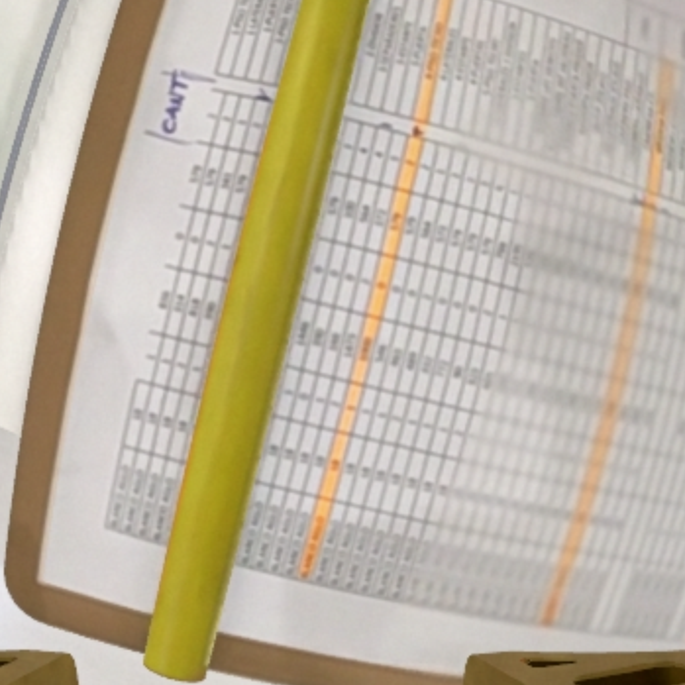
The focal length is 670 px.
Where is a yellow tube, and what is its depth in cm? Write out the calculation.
Pixel: (332, 59)
Edge pixels: (226, 295), (296, 312)
Apparent size = sqrt((296 - 226)**2 + (312 - 295)**2) = 72 px
Real size ~ 1.7 cm
Depth = focal length * real size / apparent size = 670 * 1.7 / 72 = 15.8 cm
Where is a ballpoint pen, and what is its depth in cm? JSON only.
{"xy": [26, 112], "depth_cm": 15.9}
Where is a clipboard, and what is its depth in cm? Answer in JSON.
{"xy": [644, 354], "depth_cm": 15.4}
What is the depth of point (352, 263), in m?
0.159
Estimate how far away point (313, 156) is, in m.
0.155
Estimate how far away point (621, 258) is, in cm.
15.5
